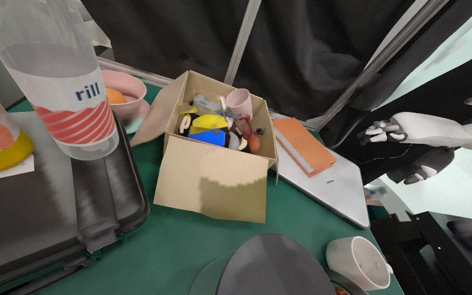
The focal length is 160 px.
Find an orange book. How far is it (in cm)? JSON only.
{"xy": [291, 134], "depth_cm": 58.9}
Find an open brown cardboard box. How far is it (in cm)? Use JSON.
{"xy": [208, 185], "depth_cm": 30.1}
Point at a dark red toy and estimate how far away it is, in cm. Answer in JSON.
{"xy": [241, 117], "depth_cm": 45.7}
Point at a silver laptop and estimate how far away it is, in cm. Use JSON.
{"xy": [325, 191], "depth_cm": 49.4}
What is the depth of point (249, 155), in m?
0.34
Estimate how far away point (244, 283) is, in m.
0.14
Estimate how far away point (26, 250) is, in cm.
15.1
